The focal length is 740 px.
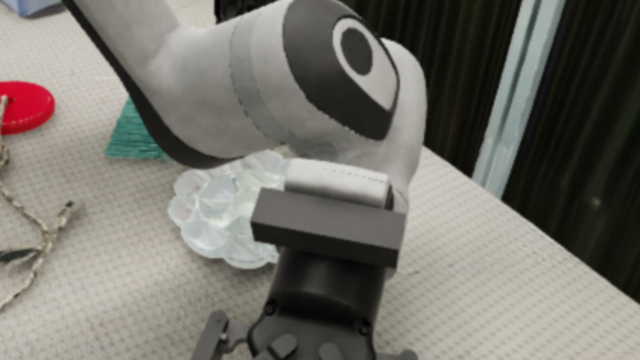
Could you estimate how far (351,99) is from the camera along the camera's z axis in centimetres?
47.3

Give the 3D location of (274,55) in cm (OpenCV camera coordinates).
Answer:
(-2.8, -7.7, 46.1)

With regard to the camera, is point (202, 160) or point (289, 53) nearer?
point (289, 53)

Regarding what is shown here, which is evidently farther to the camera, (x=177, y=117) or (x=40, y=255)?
(x=40, y=255)

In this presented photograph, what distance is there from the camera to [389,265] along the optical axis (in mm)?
447

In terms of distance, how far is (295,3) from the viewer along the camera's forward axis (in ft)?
1.545

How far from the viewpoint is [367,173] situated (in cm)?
44.7

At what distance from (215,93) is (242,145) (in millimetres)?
44

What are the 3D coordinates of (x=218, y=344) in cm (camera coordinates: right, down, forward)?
(-6.5, 10.4, 47.3)

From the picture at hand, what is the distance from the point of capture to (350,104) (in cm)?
47.4

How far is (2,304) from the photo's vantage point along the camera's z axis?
0.590 meters

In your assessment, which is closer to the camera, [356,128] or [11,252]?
[356,128]

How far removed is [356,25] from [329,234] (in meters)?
0.144

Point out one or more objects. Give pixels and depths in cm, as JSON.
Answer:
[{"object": "red disc", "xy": [32, 97], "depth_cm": 82.2}]

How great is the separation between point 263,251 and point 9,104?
353 millimetres

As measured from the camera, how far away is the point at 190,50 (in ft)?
1.685

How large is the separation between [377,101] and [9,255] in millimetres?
346

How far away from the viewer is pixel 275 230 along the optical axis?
0.444 meters
